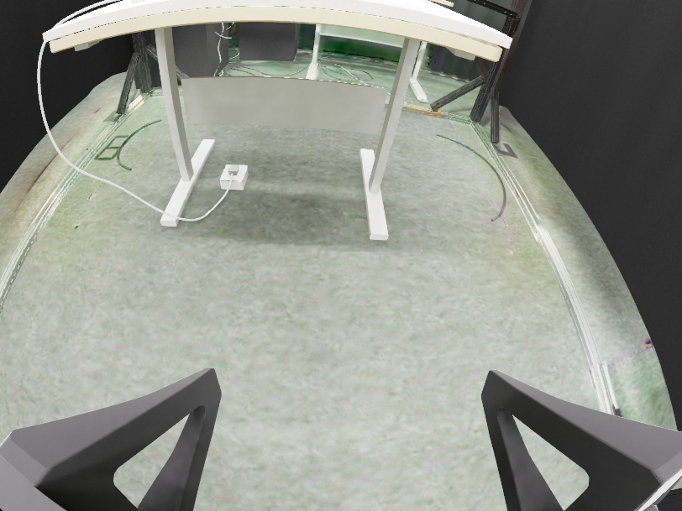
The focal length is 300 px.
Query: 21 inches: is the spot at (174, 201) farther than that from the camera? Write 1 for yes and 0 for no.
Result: 1
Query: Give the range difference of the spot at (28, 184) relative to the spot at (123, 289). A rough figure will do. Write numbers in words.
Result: seven inches
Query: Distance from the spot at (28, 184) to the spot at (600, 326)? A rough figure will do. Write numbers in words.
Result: one hundred seven inches
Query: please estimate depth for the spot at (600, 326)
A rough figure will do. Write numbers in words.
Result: thirty-five inches
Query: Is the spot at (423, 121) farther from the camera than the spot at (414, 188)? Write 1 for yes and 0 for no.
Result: 1
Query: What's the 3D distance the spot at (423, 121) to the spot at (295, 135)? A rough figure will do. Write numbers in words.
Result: thirty-one inches
